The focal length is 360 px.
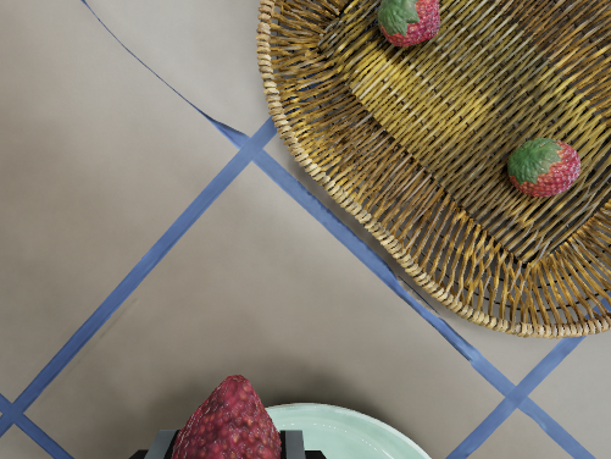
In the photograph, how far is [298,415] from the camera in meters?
0.238

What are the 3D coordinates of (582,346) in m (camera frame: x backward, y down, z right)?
(-0.251, 0.075, 0.179)

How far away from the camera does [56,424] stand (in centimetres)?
23.6

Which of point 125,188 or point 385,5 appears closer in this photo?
point 385,5

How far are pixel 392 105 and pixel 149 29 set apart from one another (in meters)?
0.158

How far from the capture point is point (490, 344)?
0.247 meters

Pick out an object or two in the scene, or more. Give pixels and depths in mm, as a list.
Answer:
- red strawberry [415,1]: 182 mm
- brown wicker basket [384,73]: 215 mm

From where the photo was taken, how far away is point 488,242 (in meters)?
0.239

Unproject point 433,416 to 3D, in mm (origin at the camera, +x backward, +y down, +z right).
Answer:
(-250, 124, 84)

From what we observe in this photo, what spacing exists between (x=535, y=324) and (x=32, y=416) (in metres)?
0.322

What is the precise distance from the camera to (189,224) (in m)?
0.227

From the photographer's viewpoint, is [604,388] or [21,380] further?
[604,388]

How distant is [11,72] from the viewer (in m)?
0.210

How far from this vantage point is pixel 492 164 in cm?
22.6

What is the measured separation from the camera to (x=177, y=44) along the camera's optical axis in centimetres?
21.4

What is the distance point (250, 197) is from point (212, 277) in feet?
0.191

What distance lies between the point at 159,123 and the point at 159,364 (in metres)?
0.158
